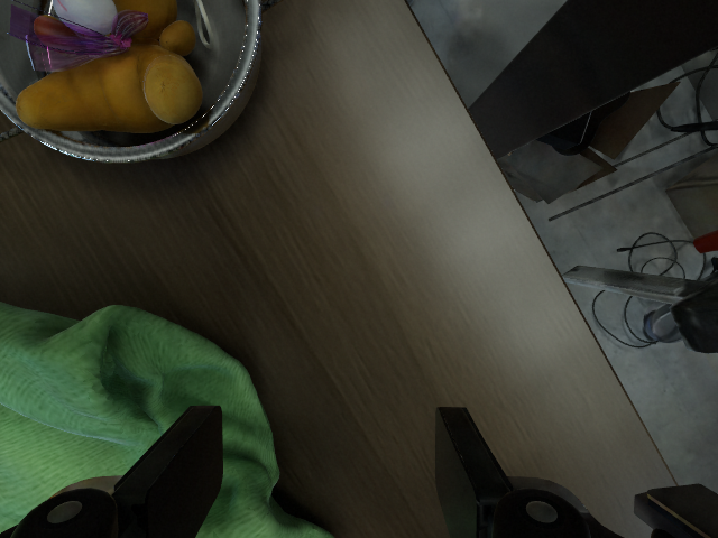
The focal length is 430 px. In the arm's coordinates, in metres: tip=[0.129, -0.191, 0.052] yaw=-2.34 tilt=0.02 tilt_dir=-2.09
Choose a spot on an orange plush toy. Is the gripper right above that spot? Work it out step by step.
Orange plush toy: at (114, 93)
Where the gripper would land: (338, 353)
Offset right in the image ≈ -0.073 m
Offset up in the image ≈ 0.098 m
Image right, in the arm's axes = (cos(yaw), sin(yaw)) = (cos(-2.34), sin(-2.34)) = (-0.696, -0.718)
Image up, in the arm's axes = (-sin(yaw), cos(yaw)) = (0.718, -0.696)
Move = offset right × image right + offset up × image up = -0.073 × (-0.696, -0.718) + 0.098 × (0.718, -0.696) = (0.121, -0.016) m
Goal = tip + move = (0.129, -0.191) + (0.121, -0.016) = (0.250, -0.207) m
Distance to move = √(0.121² + (-0.016)²) = 0.122 m
Lined up (within 0.02 m)? 0.122 ≥ 0.02, so no
